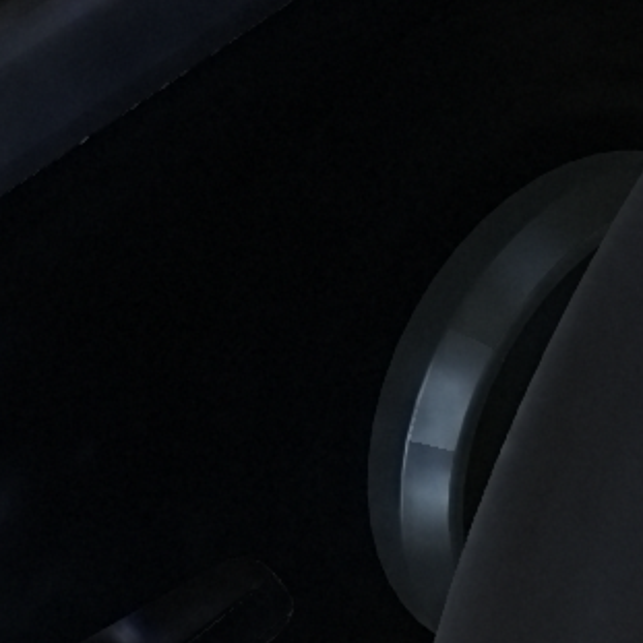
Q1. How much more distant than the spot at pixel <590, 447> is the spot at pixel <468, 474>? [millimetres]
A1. 105 mm.

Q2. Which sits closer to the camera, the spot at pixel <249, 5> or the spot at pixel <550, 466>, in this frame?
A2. The spot at pixel <550, 466>.

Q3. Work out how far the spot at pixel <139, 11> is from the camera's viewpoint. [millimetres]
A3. 107 mm.

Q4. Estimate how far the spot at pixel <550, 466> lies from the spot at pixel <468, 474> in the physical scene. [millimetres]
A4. 102 mm.

